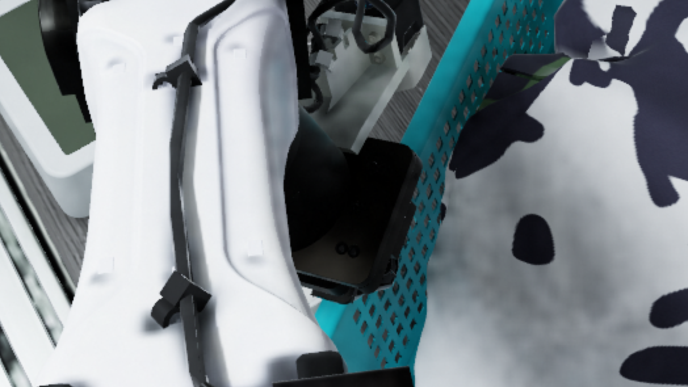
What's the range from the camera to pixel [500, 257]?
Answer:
Maybe 62.3 centimetres.
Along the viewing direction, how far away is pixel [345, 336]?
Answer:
Around 62.7 centimetres.
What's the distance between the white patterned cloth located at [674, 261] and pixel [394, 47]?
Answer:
I get 16.4 centimetres.
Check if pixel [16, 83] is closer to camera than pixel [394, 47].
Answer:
No.
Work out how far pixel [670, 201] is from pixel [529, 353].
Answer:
About 10.5 centimetres apart.
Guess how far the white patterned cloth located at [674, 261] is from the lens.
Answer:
That's 60.3 centimetres.
